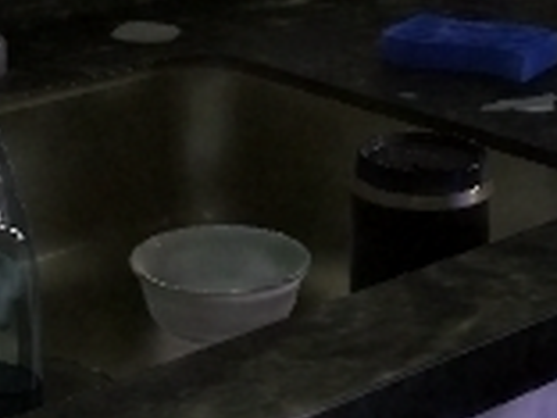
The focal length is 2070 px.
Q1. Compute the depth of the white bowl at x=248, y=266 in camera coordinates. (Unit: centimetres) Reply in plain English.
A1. The depth of the white bowl at x=248, y=266 is 141 cm.

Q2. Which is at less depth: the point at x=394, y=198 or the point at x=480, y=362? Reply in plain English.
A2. Looking at the point at x=394, y=198 and the point at x=480, y=362, what sits nearer the lens is the point at x=480, y=362.

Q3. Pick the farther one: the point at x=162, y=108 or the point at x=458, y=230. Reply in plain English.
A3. Of the point at x=162, y=108 and the point at x=458, y=230, the one with the larger depth is the point at x=162, y=108.

